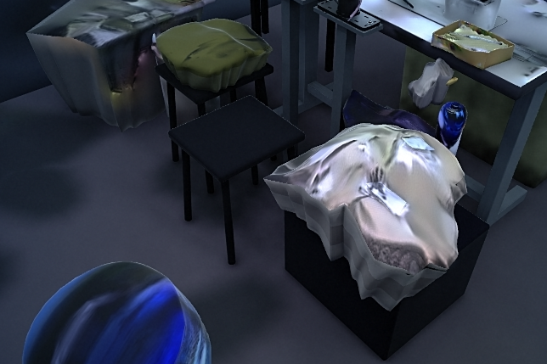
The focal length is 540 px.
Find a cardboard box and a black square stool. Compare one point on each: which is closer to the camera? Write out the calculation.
Cardboard box: pixel (485, 62), depth ≈ 139.3 cm
Black square stool: pixel (215, 148), depth ≈ 168.2 cm
Depths: 139.3 < 168.2
Closer: cardboard box
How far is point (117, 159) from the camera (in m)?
2.277
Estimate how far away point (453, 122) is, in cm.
139.8
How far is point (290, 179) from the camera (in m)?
1.457
